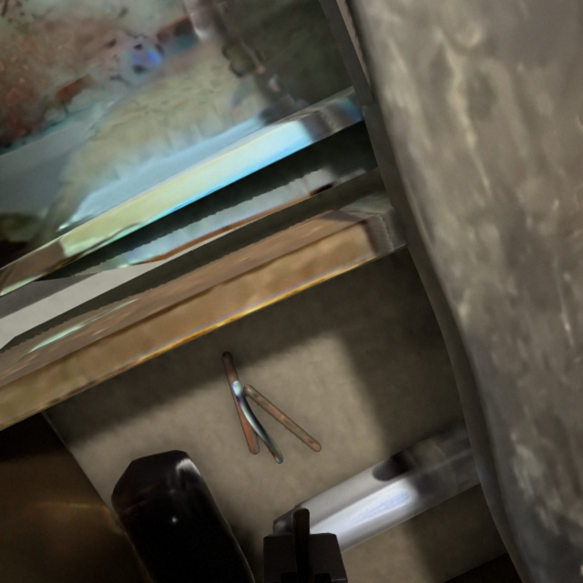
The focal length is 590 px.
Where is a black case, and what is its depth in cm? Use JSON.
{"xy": [178, 498], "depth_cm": 25.3}
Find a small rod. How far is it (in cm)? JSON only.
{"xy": [274, 447], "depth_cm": 27.2}
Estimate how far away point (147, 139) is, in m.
0.204
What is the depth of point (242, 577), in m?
0.265
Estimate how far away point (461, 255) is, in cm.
14.5
